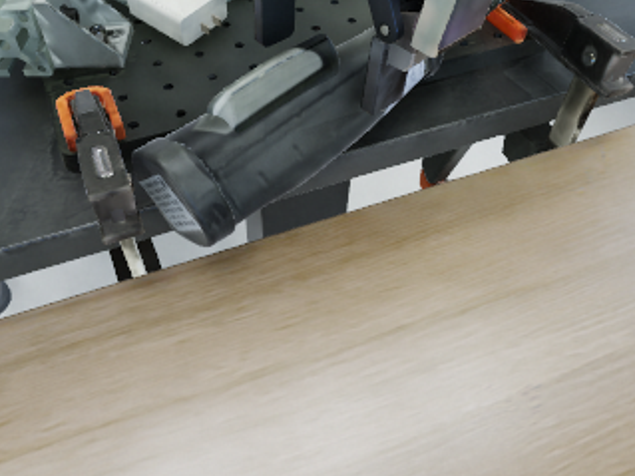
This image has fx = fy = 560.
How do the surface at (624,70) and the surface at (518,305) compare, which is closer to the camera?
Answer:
surface at (518,305)
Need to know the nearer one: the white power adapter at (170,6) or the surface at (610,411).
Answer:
surface at (610,411)
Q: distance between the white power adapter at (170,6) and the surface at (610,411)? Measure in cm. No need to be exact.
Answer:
30
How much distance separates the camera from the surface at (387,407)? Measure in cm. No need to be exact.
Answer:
22
